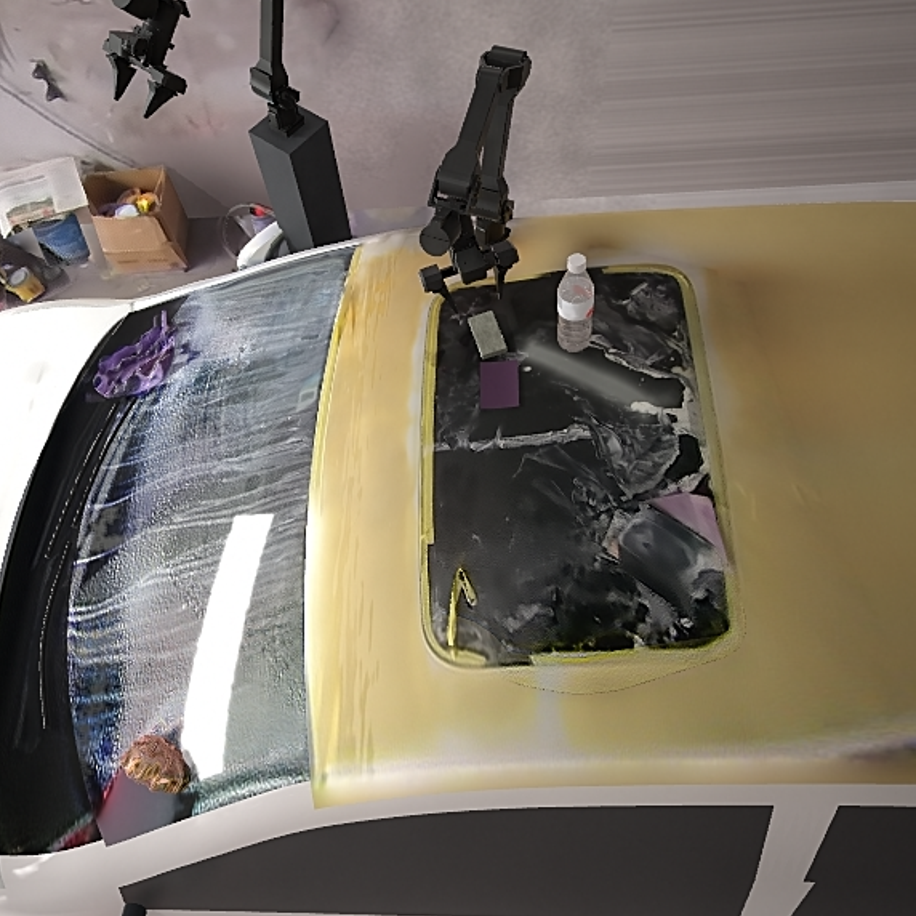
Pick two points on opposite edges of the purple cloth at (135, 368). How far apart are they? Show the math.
Actual size ≈ 26.7 cm
Edge pixels: (102, 394), (177, 335)
Size in pixels = sqrt((177 - 102)^2 + (394 - 335)^2) = 95 px
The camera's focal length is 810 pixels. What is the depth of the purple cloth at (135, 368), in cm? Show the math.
Distance from the camera = focal length * actual size / size in pixels = 810 * 26.7 / 95 = 227.7 cm
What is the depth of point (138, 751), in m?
1.541
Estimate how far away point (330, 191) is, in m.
2.132
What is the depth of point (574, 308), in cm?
145.7
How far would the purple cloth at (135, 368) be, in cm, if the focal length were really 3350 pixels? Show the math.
Distance from the camera = focal length * actual size / size in pixels = 3350 * 26.7 / 95 = 941.5 cm
